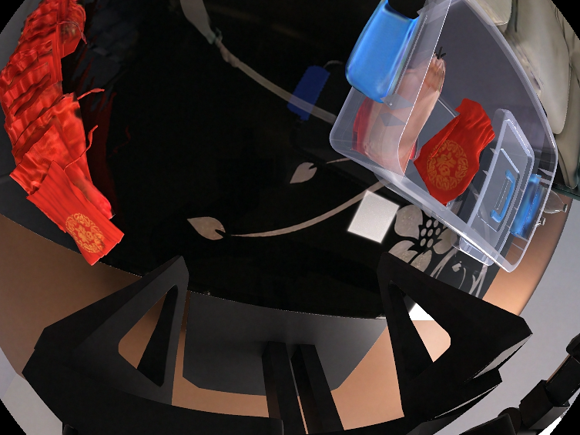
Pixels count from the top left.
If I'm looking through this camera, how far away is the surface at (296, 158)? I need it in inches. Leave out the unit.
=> 10.0
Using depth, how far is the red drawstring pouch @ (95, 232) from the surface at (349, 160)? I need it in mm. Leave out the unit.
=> 324
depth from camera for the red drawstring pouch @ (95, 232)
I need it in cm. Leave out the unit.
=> 21.8
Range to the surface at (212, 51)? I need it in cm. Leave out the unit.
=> 19.7
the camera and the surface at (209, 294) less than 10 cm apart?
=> no
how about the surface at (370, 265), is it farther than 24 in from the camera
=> no
